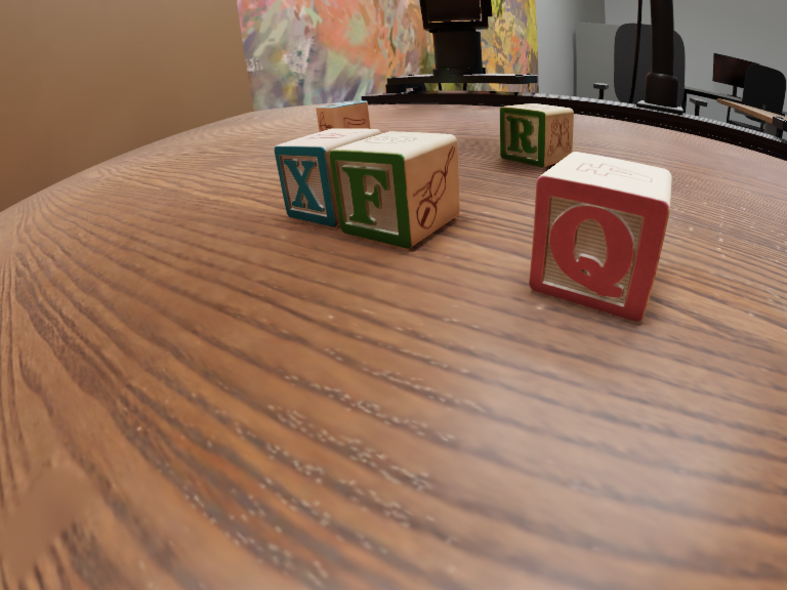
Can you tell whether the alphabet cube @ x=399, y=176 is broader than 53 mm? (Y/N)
N
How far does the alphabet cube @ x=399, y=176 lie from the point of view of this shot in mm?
approx. 108 mm
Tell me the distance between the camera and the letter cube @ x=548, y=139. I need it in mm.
approx. 180 mm
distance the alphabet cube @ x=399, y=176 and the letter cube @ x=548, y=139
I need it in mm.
approx. 115 mm
